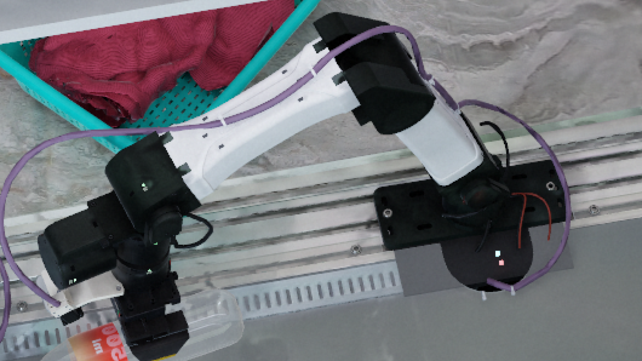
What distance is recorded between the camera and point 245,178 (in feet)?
12.74

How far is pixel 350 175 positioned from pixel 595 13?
1.072 feet

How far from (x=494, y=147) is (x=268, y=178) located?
0.24 meters

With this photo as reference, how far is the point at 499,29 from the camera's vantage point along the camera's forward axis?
3969 millimetres

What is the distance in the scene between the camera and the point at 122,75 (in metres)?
3.85

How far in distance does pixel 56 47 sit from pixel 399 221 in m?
0.40

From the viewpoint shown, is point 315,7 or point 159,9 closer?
point 159,9

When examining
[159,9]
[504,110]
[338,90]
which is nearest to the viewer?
[159,9]

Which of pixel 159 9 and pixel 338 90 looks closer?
pixel 159 9

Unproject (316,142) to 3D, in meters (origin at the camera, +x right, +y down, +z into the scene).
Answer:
(-0.004, -0.040, 3.900)

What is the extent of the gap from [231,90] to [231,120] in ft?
1.19

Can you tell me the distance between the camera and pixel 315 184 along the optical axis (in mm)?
3898

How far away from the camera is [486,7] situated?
13.062 feet

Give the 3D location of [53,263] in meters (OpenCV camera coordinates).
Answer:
(-0.254, 0.079, 3.497)

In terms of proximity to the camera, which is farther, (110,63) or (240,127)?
(110,63)

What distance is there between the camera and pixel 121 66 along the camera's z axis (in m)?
3.85

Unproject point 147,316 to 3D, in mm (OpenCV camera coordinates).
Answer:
(-170, 133, 3593)

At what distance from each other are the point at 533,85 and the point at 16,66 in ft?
1.83

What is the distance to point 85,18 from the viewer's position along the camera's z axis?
2876mm

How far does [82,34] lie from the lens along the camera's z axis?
386.9 centimetres

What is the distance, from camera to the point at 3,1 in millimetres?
2880

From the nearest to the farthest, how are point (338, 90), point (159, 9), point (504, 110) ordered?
point (159, 9)
point (338, 90)
point (504, 110)

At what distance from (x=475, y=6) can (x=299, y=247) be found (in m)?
0.35
